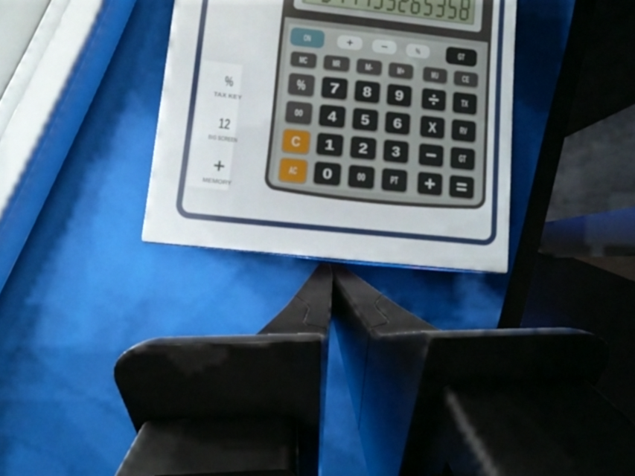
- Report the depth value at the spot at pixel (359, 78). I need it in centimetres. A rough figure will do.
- 10 cm.
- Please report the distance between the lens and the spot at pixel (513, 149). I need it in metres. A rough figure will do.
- 0.15 m.
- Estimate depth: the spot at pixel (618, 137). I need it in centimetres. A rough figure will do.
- 31 cm.
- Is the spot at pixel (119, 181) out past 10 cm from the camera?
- Yes.
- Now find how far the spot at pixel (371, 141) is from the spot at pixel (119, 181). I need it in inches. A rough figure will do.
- 5 in.
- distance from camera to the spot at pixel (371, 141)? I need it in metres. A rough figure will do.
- 0.10 m.
